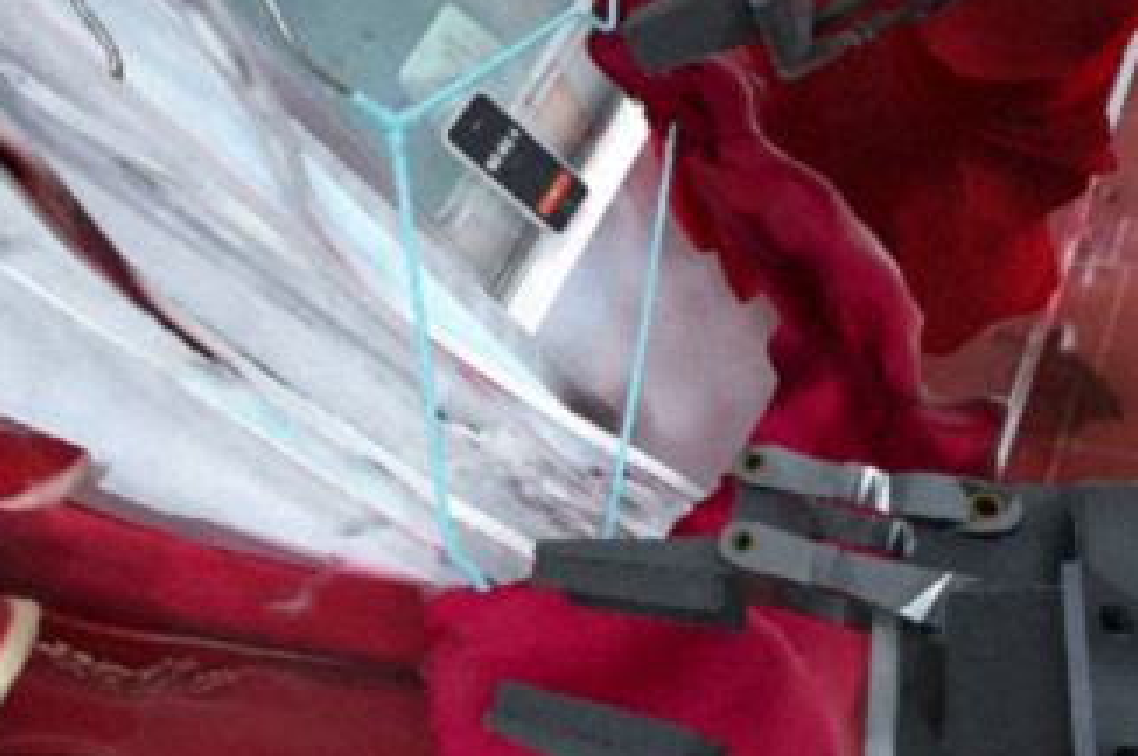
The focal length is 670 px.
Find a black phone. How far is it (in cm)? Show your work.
Location: (533, 190)
Edge pixels: (456, 112), (577, 216)
Apparent size = sqrt((577 - 456)**2 + (216 - 112)**2) = 160 px
Actual size ~ 16.9 cm
Depth = focal length * actual size / apparent size = 670 * 16.9 / 160 = 70.8 cm
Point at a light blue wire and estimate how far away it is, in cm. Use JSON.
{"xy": [393, 124], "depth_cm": 18.8}
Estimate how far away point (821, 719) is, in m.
0.260
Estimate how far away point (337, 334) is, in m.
0.469
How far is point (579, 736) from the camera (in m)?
0.153
